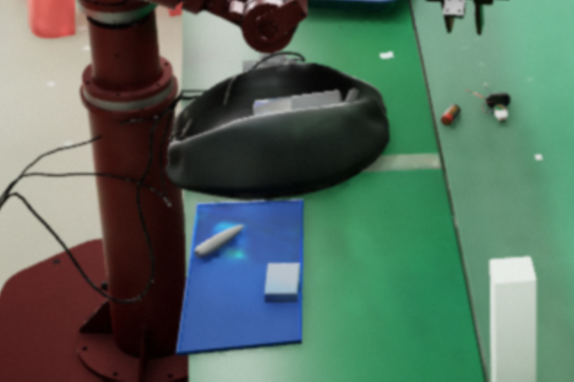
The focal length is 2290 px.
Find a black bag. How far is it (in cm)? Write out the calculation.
Position in the image: (343, 149)
Edges: (169, 138), (386, 111)
Apparent size = √((386 - 169)² + (138 - 111)²) = 219 px
Real size ≈ 30.1 cm
Depth = focal length × real size / apparent size = 2290 × 30.1 / 219 = 314.7 cm
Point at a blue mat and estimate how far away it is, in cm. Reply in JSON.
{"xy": [239, 316], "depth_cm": 276.7}
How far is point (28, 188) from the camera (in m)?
4.457
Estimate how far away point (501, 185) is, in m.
3.001
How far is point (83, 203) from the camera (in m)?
4.405
